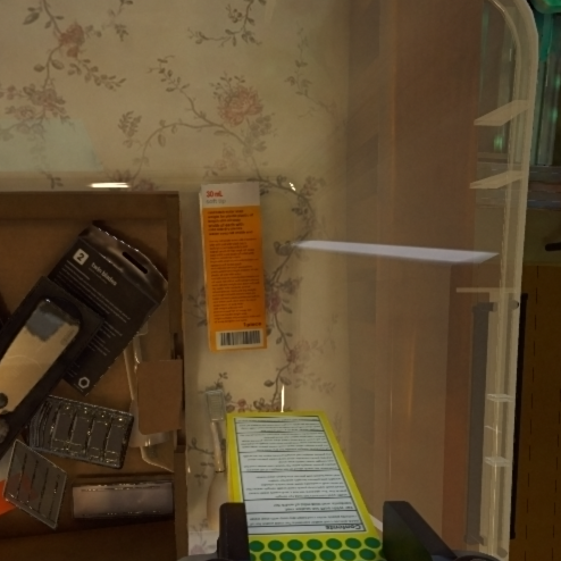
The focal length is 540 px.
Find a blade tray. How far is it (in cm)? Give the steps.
Position in the image: (82, 420)
Edge pixels: (72, 459), (85, 403)
Size in the image = √((85 − 72)² + (459 − 403)²) = 57 px
Actual size ≈ 4.9 cm
Depth = focal length × actual size / size in the image = 540 × 4.9 / 57 = 46.4 cm
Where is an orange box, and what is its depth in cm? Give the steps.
Position in the image: (229, 256)
Edge pixels: (228, 184), (237, 350)
Size in the image = √((237 − 228)² + (350 − 184)²) = 166 px
Actual size ≈ 13.5 cm
Depth = focal length × actual size / size in the image = 540 × 13.5 / 166 = 43.9 cm
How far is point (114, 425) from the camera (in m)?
0.460
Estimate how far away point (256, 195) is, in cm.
43.7
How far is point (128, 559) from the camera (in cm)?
43.3
